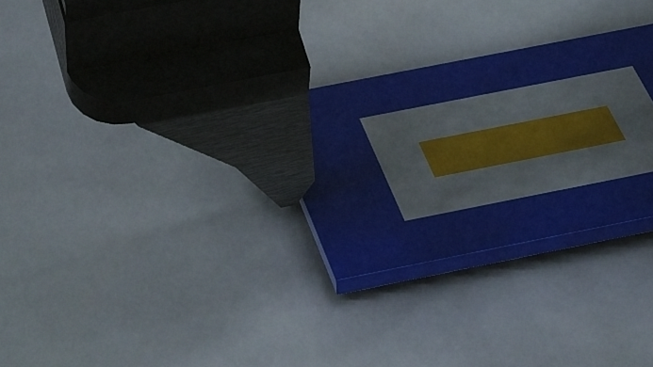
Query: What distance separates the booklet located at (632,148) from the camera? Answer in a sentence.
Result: The booklet located at (632,148) appears at a camera distance of 18.0 in.
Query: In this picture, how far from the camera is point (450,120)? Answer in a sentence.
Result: The distance from the camera to point (450,120) is 18.3 in.
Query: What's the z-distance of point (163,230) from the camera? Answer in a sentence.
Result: Relative to the camera, point (163,230) sits at a depth of 18.0 in.
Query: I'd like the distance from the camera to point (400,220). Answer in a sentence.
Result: Measured from the camera, point (400,220) is 17.6 in away.
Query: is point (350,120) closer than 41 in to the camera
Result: Yes
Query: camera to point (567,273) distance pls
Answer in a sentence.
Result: In camera coordinates, point (567,273) has a depth of 17.6 in.
